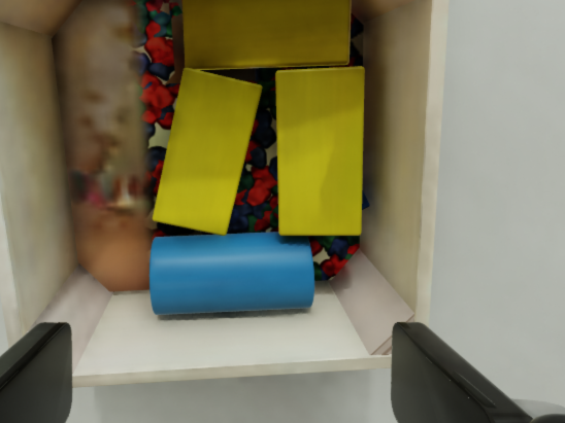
the blue cylinder at (262, 255) alignment move from the tool axis (m) = 0.012 right, 0.011 up
the blue cylinder at (262, 255) depth along approach from the gripper tips (m) = 0.050
the point at (19, 22) L/R of the jaws = left
